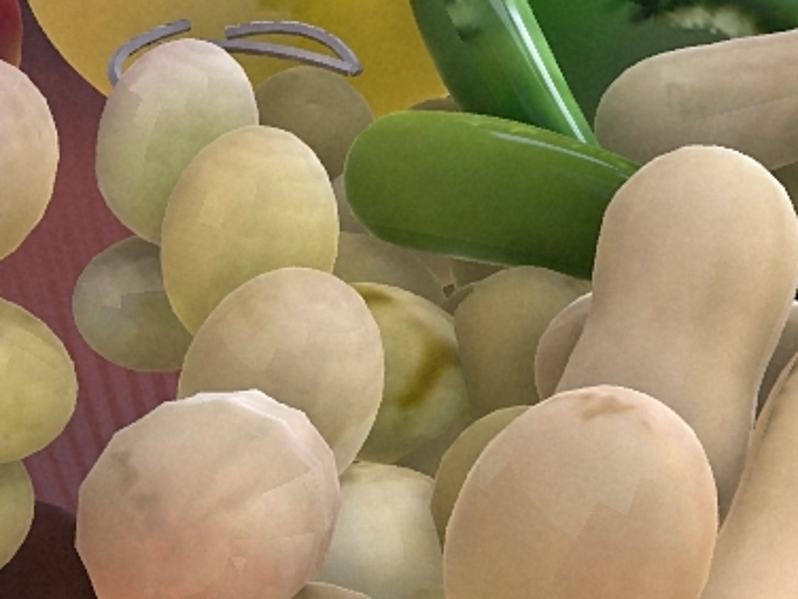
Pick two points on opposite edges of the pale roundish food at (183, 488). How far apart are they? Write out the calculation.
Actual size ≈ 1.5 cm
Edges: (123, 428), (291, 596)
Size in pixels = sqrt((291 - 123)^2 + (596 - 428)^2) = 238 px
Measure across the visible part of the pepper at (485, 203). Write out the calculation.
Actual size ≈ 1.4 cm
Edges: (474, 261), (502, 119)
Size in pixels = sqrt((502 - 474)^2 + (261 - 119)^2) = 145 px
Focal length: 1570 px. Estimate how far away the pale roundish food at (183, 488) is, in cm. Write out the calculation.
Depth = focal length * actual size / size in pixels = 1570 * 1.5 / 238 = 9.9 cm
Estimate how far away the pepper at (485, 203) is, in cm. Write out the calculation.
Depth = focal length * actual size / size in pixels = 1570 * 1.4 / 145 = 15.2 cm
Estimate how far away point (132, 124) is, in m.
0.157
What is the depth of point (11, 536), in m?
0.155
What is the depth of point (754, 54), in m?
0.162
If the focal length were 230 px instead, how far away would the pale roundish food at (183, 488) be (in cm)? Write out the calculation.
Depth = focal length * actual size / size in pixels = 230 * 1.5 / 238 = 1.4 cm
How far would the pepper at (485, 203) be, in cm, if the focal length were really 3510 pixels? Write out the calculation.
Depth = focal length * actual size / size in pixels = 3510 * 1.4 / 145 = 33.9 cm
